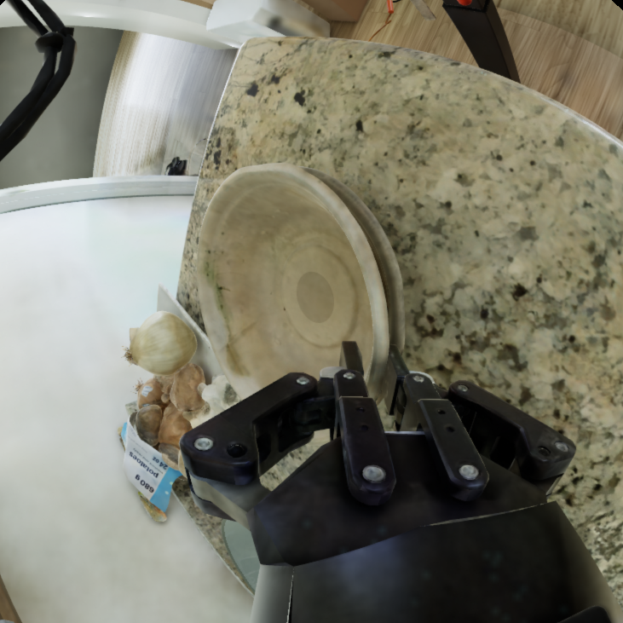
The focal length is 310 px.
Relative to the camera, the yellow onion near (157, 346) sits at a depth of 372 millimetres.
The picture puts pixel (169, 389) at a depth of 453 millimetres.
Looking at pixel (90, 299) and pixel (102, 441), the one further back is pixel (90, 299).
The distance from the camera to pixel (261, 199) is 225 millimetres.
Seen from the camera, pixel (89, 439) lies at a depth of 455 millimetres.
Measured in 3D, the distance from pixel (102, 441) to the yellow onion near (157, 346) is 293 millimetres.
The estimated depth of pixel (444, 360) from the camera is 210 millimetres.
